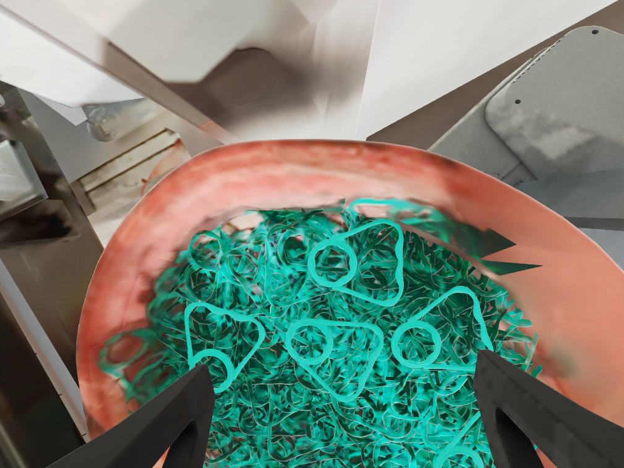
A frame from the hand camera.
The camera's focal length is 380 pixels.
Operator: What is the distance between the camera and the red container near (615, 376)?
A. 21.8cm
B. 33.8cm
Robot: A
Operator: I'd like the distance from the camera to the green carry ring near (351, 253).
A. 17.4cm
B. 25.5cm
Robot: B
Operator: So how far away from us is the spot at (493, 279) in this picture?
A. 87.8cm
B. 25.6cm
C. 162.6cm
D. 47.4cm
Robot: B
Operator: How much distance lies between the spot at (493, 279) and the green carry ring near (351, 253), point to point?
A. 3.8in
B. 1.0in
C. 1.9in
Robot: A
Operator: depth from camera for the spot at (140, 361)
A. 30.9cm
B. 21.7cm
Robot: A
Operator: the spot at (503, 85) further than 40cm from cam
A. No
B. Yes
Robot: B
